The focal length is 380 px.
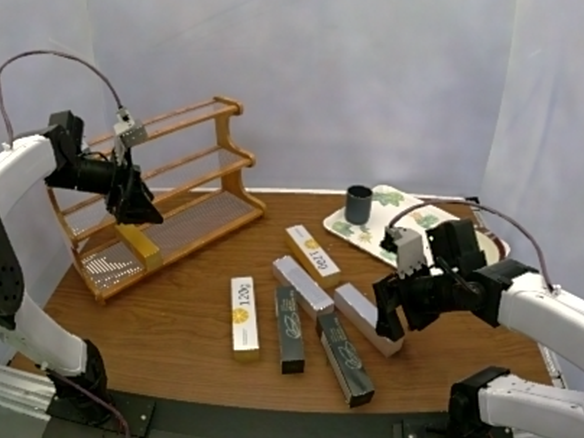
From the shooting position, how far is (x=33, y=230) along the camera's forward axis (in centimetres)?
76.0

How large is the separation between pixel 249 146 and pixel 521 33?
849 millimetres

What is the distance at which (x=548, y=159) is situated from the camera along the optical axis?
0.757 metres

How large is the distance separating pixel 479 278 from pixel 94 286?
728mm

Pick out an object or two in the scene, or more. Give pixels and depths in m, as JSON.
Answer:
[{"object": "black toothpaste box", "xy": [330, 333], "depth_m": 0.661}, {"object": "white toothpaste box", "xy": [243, 333], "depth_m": 0.665}, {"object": "brown wooden shelf", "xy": [192, 223], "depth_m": 0.973}, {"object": "silver toothpaste box", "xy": [314, 298], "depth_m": 0.742}, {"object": "dark cup", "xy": [359, 217], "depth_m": 0.981}]

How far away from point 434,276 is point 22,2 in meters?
0.981

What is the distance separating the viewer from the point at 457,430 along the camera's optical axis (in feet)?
1.507

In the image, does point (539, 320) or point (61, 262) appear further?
point (61, 262)

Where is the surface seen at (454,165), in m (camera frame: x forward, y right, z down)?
(1.113, 0.504, -0.170)

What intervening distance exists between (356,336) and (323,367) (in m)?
0.100

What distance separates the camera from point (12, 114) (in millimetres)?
652

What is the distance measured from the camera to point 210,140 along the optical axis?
1109mm

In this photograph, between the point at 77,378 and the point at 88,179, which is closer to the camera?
the point at 77,378

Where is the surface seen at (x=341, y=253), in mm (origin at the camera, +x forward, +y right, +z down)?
(915, 120, 83)

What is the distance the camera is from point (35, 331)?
1.169 ft

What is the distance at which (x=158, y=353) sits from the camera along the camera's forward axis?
26.07 inches

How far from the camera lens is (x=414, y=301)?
1.786 feet

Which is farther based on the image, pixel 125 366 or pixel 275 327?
pixel 275 327
